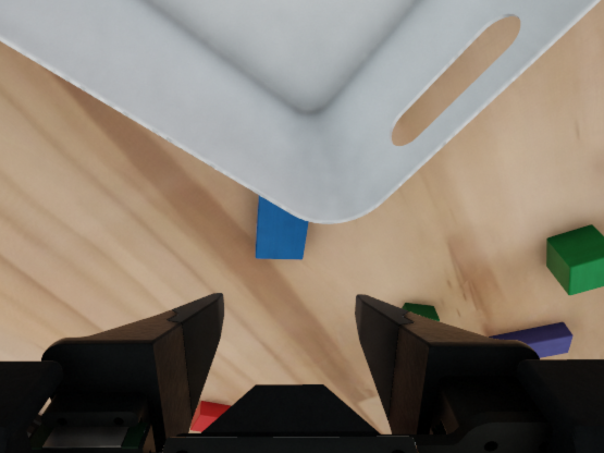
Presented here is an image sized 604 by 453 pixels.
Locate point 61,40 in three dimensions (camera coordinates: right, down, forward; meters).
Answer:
(-0.076, -0.058, 0.134)

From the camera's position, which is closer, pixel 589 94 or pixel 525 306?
pixel 589 94

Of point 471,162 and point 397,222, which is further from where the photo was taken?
point 397,222

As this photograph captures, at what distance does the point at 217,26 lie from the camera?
0.197 metres

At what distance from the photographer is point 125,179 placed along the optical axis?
0.243 metres

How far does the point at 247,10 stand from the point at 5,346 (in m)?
0.307

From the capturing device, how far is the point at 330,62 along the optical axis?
0.212 m

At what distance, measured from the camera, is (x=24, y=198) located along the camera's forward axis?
0.244 m

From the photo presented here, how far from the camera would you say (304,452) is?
0.079 meters

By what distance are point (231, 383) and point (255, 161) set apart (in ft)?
0.898

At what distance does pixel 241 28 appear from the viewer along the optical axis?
0.199 meters

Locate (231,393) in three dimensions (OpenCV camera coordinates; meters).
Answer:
(-0.065, 0.154, 0.390)

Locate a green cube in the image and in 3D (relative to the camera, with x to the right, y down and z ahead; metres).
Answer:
(577, 251), at (0.179, 0.016, 0.285)

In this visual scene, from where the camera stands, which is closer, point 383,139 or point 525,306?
point 383,139

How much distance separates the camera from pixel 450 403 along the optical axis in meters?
0.103

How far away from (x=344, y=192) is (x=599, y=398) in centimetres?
11.1

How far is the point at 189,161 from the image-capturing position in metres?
0.240

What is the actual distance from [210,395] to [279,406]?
334 millimetres
